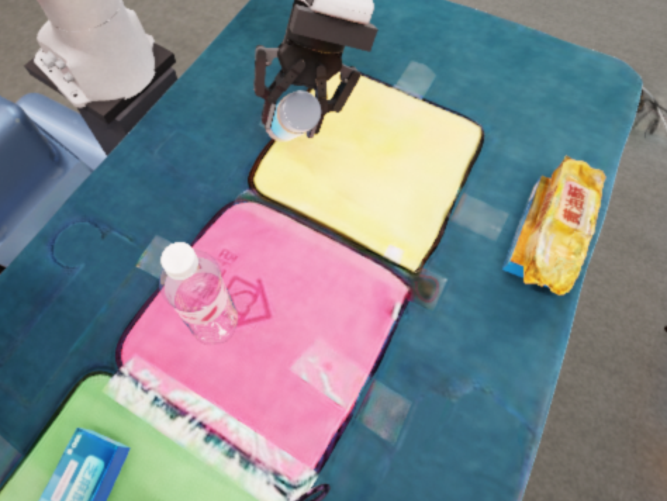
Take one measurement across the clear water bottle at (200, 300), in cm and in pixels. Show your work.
Actual size: about 5.5 cm
Endpoints: (178, 315), (225, 285)
Apparent size = sqrt((225 - 178)^2 + (315 - 285)^2) = 56 px
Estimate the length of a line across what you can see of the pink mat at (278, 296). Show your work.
Actual size: about 25.8 cm
Endpoints: (219, 408), (313, 230)
Apparent size = sqrt((313 - 219)^2 + (408 - 230)^2) = 201 px
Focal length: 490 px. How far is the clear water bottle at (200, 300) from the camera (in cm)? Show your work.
Depth = focal length * actual size / apparent size = 490 * 5.5 / 56 = 48.1 cm
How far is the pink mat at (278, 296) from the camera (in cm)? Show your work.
Depth = focal length * actual size / apparent size = 490 * 25.8 / 201 = 62.9 cm
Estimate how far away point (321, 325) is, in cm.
62.8
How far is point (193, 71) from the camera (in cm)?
86.9
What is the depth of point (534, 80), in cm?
82.7
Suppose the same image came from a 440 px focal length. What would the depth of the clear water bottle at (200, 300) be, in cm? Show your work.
Depth = focal length * actual size / apparent size = 440 * 5.5 / 56 = 43.2 cm
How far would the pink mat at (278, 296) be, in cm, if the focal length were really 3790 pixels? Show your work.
Depth = focal length * actual size / apparent size = 3790 * 25.8 / 201 = 486.5 cm
